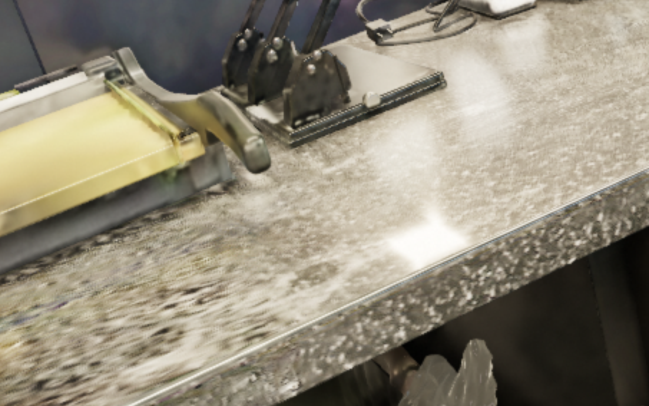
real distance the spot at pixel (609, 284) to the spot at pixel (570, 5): 43 cm
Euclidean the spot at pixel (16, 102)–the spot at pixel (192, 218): 36 cm
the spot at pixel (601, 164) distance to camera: 51 cm
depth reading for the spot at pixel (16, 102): 89 cm
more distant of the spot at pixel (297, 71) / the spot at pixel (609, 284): the spot at pixel (297, 71)
